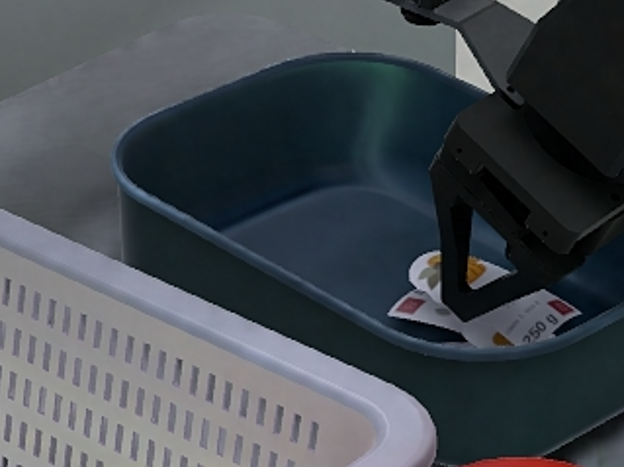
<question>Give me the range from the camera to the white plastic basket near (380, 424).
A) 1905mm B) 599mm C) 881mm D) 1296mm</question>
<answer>C</answer>
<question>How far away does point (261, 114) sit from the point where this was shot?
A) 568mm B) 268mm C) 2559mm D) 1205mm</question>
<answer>D</answer>
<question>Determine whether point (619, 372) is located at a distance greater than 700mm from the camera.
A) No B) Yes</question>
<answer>B</answer>
